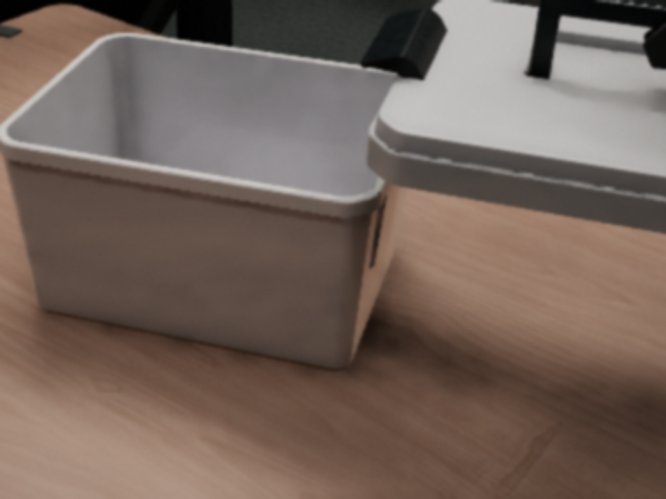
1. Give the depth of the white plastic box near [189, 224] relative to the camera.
Close to 63cm.
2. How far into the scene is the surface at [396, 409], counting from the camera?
The surface at [396, 409] sits about 64cm away.
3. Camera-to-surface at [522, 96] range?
54cm, roughly.
